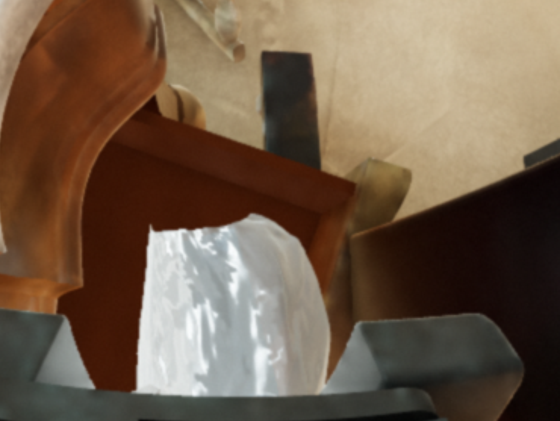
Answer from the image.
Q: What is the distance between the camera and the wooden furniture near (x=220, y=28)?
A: 587 mm
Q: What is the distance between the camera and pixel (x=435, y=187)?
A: 721 mm
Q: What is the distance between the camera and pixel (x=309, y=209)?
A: 337 mm
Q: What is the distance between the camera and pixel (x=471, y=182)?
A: 735 mm
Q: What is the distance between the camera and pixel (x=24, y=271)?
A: 146 mm
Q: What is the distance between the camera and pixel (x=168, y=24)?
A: 689 mm
